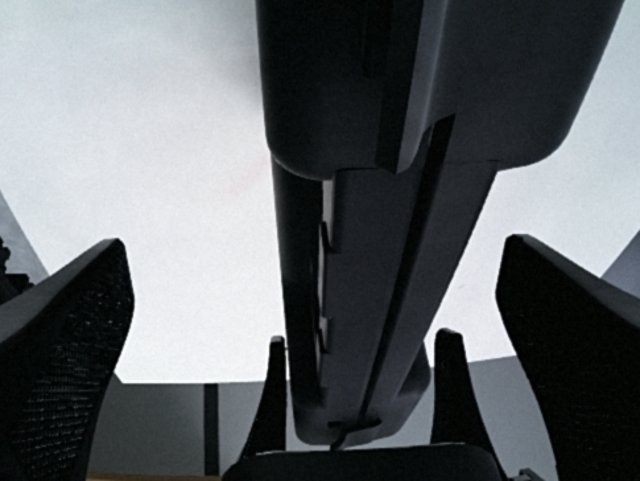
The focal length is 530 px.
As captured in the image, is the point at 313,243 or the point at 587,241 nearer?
the point at 313,243

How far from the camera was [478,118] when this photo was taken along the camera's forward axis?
2.89 inches

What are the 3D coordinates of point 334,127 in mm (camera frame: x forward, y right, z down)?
(73, 2, -16)

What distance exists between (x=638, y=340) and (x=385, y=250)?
49 millimetres

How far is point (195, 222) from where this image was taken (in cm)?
44.5

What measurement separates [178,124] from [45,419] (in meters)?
0.30

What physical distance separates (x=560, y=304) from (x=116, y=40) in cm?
29.0

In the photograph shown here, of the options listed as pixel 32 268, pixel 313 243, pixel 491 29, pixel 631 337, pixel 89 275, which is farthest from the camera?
pixel 32 268

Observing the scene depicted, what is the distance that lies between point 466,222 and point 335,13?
51 mm

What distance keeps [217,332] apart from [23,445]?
1.841 feet

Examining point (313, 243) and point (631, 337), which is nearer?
point (631, 337)

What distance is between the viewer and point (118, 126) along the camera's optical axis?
34.7cm

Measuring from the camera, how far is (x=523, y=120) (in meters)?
0.07

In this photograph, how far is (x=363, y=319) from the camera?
0.12 meters

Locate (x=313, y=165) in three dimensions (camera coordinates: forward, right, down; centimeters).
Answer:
(8.0, -0.1, -1.1)

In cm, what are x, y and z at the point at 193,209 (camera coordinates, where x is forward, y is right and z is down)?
(43.0, -10.5, -2.5)

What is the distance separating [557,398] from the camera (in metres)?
0.10

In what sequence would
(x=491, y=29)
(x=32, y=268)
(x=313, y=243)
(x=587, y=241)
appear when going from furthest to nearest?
(x=32, y=268) > (x=587, y=241) > (x=313, y=243) > (x=491, y=29)

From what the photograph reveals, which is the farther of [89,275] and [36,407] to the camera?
[89,275]

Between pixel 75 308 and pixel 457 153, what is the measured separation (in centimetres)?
7.8

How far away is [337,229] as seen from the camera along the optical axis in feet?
0.30

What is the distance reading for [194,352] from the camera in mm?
666

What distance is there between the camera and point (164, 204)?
42.1 cm
